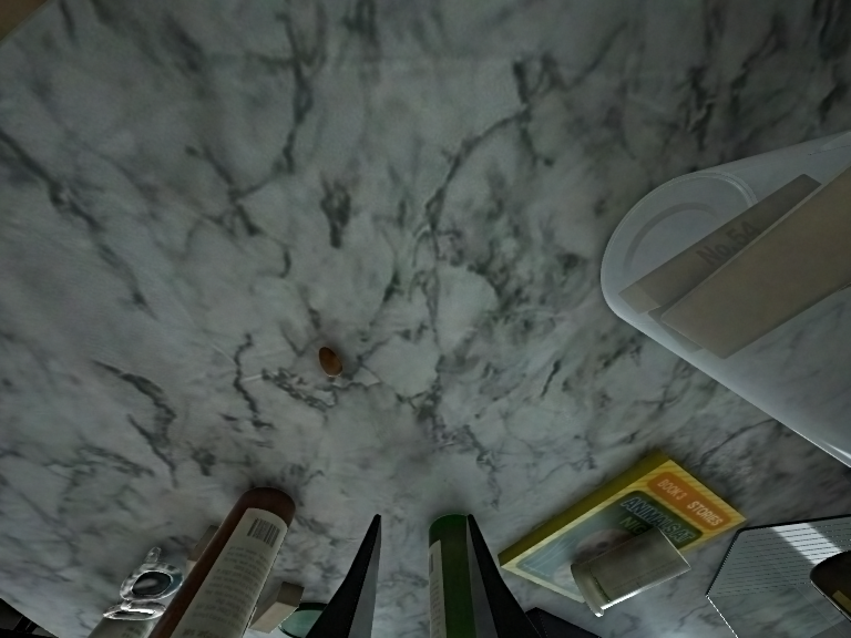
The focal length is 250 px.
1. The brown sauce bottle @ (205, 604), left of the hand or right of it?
left
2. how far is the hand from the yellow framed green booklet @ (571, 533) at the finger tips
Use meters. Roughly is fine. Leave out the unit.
0.20
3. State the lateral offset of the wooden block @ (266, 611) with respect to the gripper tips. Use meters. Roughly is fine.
left by 0.17
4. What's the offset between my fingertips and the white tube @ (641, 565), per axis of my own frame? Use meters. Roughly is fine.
right by 0.18, down by 0.12, forward by 0.09
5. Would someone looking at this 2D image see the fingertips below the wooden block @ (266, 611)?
no
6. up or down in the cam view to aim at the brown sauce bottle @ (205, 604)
down
